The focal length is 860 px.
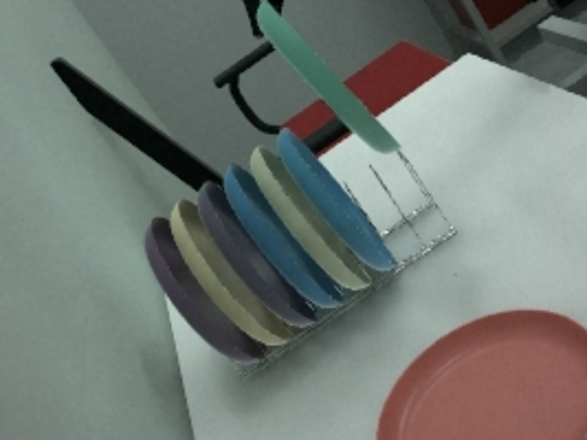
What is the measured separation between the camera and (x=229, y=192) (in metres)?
0.911

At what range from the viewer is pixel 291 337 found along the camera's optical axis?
0.972m

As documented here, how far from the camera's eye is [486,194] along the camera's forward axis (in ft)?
3.265

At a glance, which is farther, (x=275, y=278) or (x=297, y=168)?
(x=275, y=278)

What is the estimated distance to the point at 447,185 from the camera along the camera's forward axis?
3.480 feet

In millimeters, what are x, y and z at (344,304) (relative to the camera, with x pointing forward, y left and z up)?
(970, -56, -93)

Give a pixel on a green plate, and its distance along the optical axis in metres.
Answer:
(293, 49), 0.756 metres

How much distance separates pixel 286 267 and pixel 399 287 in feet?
0.466

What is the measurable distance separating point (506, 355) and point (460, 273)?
15.3 cm

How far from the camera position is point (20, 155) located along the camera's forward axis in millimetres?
1033

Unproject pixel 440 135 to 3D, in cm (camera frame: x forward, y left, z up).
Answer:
(117.6, -20.0, 11.6)

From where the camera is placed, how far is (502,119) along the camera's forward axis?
1.112m

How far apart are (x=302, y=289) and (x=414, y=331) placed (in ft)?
0.393

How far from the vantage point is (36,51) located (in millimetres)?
1616

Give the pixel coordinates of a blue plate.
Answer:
(304,168)

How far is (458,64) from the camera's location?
132.8 centimetres

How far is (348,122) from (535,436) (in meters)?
0.301

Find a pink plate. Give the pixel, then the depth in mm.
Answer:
(473, 399), 749 mm
